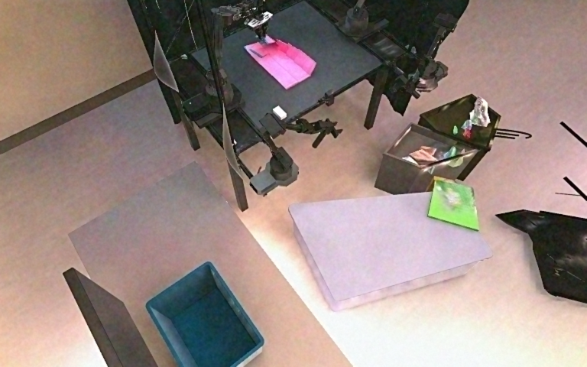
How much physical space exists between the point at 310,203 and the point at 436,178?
765 mm

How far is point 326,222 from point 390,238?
355mm

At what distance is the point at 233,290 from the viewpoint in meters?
1.612

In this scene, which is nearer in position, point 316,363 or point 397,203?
point 316,363

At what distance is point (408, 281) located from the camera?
2057 mm

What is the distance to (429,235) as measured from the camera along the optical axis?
2.176m

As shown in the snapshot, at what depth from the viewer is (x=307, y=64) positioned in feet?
7.098

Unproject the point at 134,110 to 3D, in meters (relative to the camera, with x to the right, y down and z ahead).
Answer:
(-1.215, -0.557, 3.024)

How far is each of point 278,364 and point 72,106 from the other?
2457 mm

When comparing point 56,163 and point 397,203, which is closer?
point 397,203

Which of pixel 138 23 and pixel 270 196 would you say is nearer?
pixel 138 23

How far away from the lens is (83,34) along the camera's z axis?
2.587m

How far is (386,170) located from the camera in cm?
247.4

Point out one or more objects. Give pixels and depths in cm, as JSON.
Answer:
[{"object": "green box", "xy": [462, 209], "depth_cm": 223.7}, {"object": "blue crate", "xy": [202, 327], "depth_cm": 153.3}, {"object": "storage box", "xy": [369, 267], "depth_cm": 208.1}]

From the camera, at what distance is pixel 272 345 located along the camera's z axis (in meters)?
1.508

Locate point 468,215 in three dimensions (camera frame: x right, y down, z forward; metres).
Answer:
(0.976, 0.182, 2.217)

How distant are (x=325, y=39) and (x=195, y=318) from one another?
167.8cm

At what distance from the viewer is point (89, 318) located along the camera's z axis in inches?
39.48
